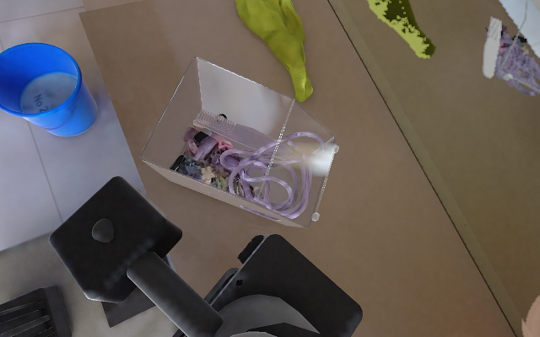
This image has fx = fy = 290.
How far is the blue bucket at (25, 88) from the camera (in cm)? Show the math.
Physical size ~ 29.9 cm
Edges: (48, 43), (48, 132)
Size in the image = 132 - 43 = 89 px
Distance from the camera = focal length * physical size / size in the image = 290 * 29.9 / 89 = 97.4 cm
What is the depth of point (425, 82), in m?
0.41
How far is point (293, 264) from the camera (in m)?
0.15
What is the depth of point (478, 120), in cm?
35.9
